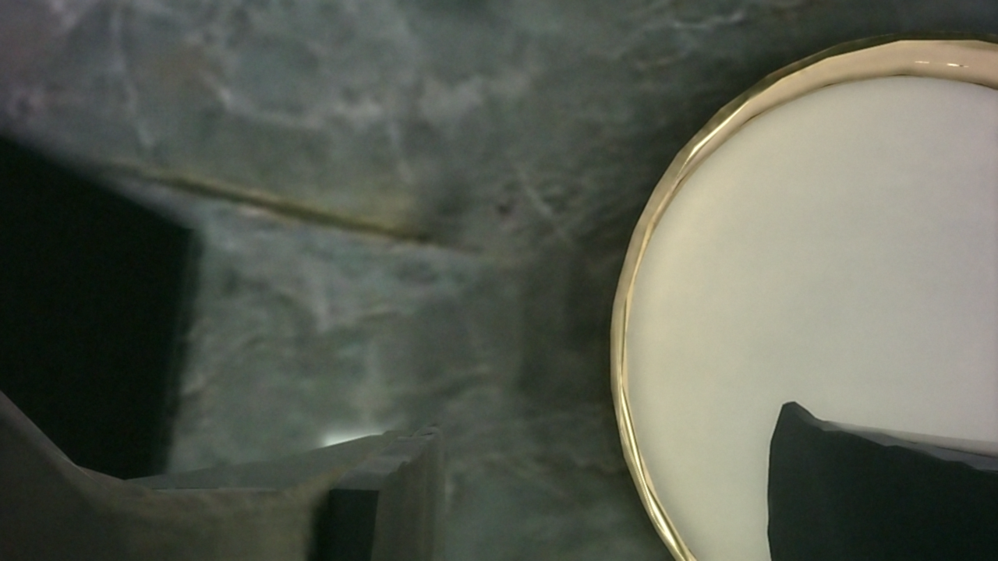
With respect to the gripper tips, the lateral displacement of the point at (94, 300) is 60 mm to the left.
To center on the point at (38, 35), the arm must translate left.
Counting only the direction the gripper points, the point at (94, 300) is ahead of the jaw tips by 38 mm.
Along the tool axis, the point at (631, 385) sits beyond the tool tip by 40 mm.
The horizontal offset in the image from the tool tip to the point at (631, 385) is 8 mm to the right.
